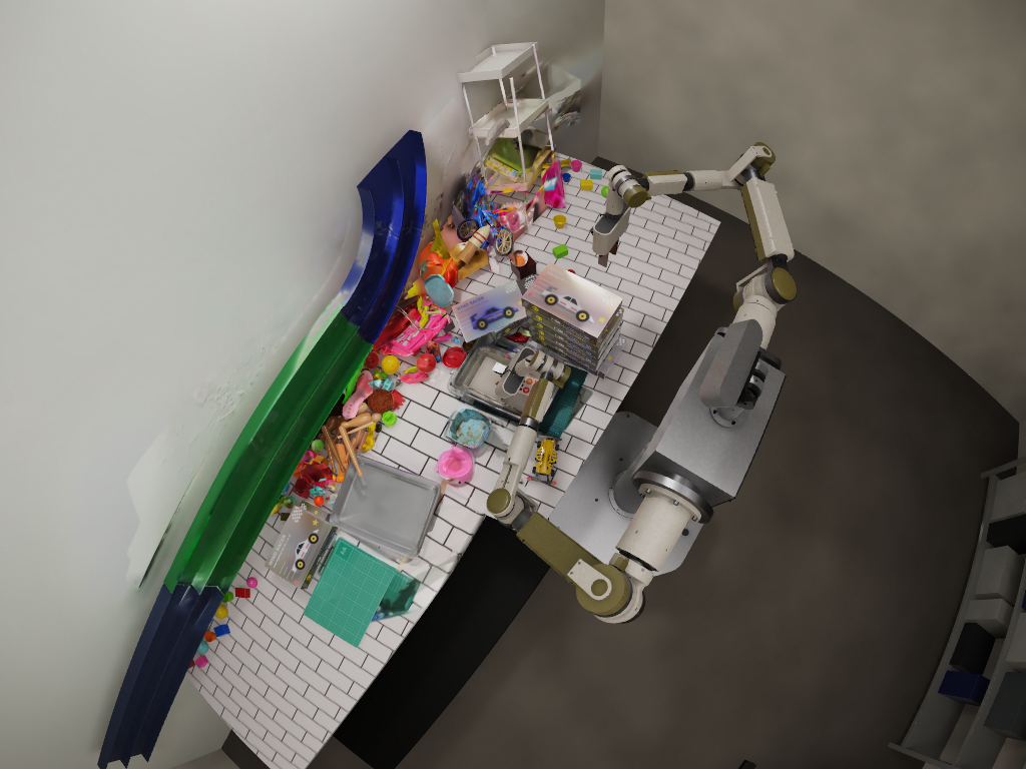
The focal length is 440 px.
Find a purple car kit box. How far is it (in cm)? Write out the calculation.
Position in the image: (505, 309)
Endpoints: (483, 293), (498, 329)
Apparent span = sqrt((498 - 483)**2 + (329 - 293)**2) = 39 px
Actual span ~ 12.6 cm
Depth = focal length * actual span / apparent span = 440 * 12.6 / 39 = 142.2 cm
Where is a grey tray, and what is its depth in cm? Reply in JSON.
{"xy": [405, 501], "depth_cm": 132.3}
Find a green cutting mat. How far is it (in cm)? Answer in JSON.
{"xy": [338, 606], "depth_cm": 120.2}
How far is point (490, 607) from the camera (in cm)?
147.3
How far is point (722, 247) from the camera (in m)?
2.493
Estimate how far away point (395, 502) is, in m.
1.324
